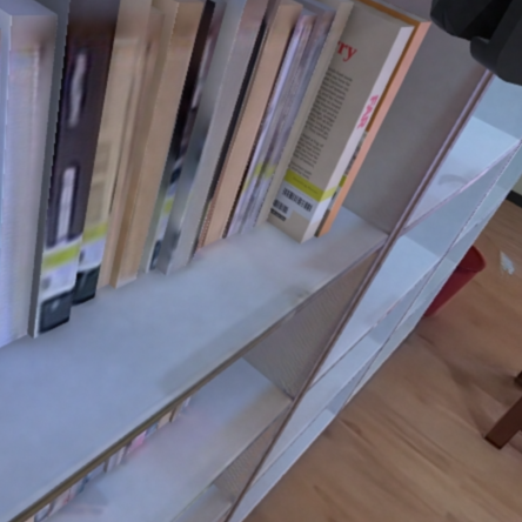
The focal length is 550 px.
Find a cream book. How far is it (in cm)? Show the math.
Pixel: (318, 161)
Edges: (275, 226), (375, 8)
Span in pixels = sqrt((375 - 275)**2 + (226 - 8)**2) = 240 px
Physical span ~ 20.9 cm
Distance from the camera = focal length * physical span / span in pixels = 550 * 20.9 / 240 = 47.9 cm
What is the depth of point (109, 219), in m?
0.373
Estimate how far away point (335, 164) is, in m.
0.486
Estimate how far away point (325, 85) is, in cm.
46.8
